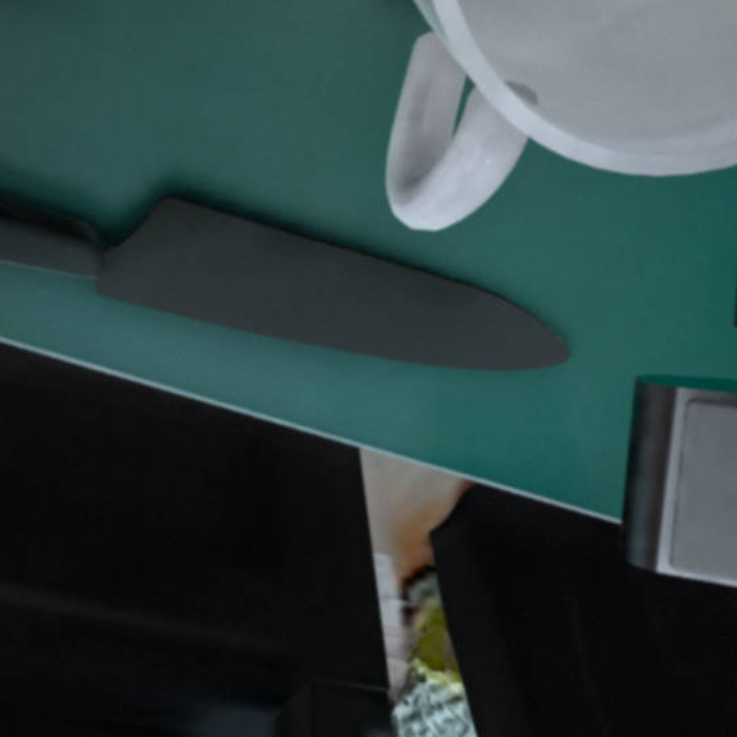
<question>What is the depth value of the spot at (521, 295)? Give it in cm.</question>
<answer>32.8 centimeters.</answer>
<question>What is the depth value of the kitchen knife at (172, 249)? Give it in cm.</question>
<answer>28.2 centimeters.</answer>
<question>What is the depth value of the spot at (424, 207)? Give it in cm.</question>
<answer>16.3 centimeters.</answer>
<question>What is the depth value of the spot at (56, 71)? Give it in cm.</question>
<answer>25.0 centimeters.</answer>
